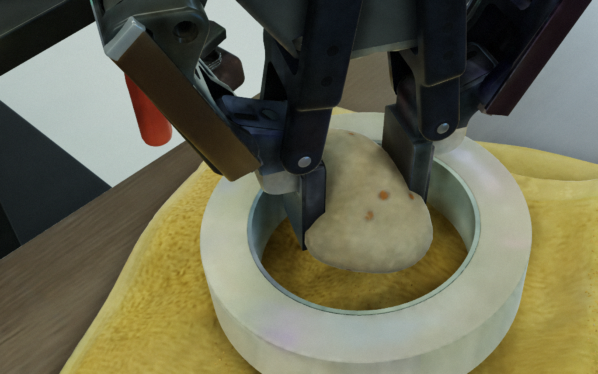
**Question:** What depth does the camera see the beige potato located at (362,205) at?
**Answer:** About 230 mm

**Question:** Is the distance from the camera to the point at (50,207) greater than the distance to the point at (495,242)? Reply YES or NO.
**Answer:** YES

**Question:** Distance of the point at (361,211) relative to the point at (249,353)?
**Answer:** About 59 mm

